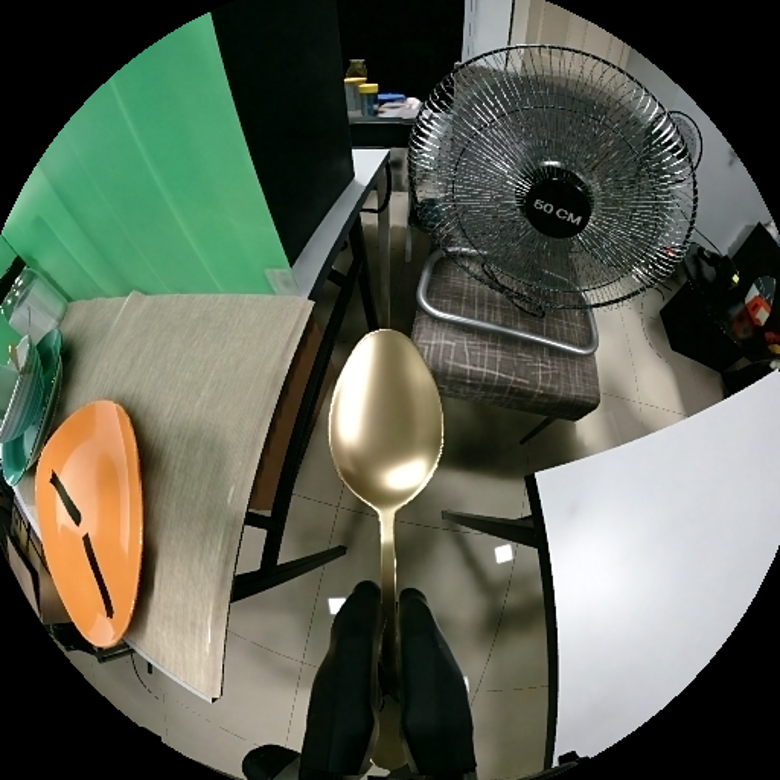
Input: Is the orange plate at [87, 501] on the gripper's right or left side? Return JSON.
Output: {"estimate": "left"}
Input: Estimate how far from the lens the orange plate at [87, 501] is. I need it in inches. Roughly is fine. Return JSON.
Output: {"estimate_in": 6}
